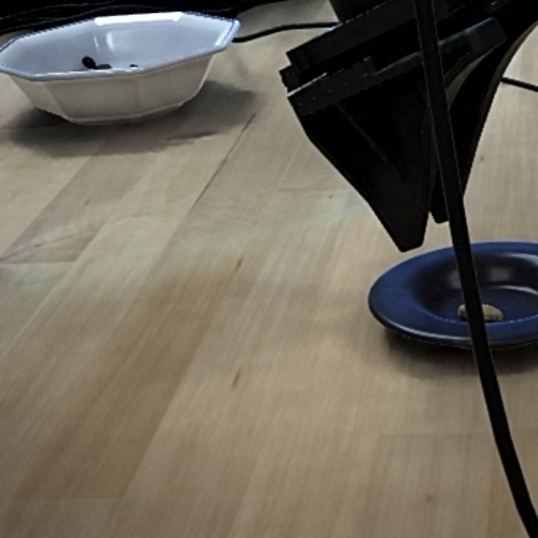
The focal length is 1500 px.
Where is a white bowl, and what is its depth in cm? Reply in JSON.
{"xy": [181, 53], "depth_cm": 109.7}
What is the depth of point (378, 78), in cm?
60.1
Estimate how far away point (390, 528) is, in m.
0.52
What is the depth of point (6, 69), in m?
1.00
